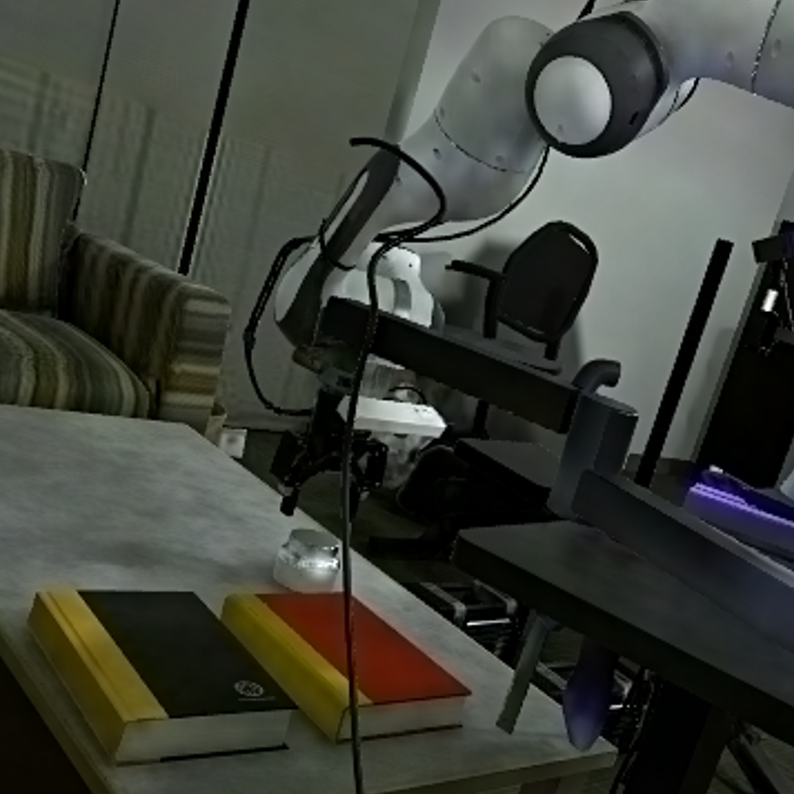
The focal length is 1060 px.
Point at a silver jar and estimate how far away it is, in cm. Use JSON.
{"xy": [316, 570], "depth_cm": 132.2}
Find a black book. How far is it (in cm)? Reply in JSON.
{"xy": [147, 697], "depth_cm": 89.4}
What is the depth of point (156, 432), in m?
1.813
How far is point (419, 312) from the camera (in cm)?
116.1
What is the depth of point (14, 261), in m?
2.406
